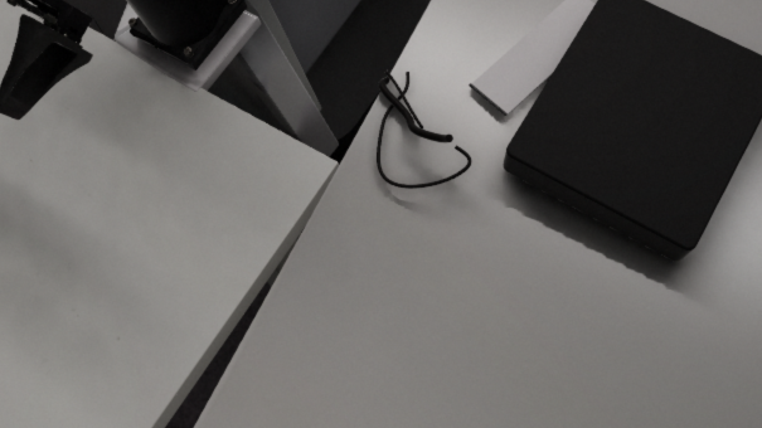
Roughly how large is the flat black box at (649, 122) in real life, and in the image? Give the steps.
Real span: about 17.6 cm
Endpoints: (552, 73), (736, 167)
Apparent span = sqrt((736 - 552)^2 + (167 - 73)^2) = 207 px
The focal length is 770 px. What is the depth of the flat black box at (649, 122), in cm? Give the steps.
Distance = focal length * real span / apparent span = 770 * 17.6 / 207 = 65.5 cm
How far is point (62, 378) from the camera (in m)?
0.656
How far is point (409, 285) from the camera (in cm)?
67.1
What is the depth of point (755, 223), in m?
0.677
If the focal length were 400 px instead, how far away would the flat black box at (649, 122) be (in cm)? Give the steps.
Distance = focal length * real span / apparent span = 400 * 17.6 / 207 = 34.0 cm
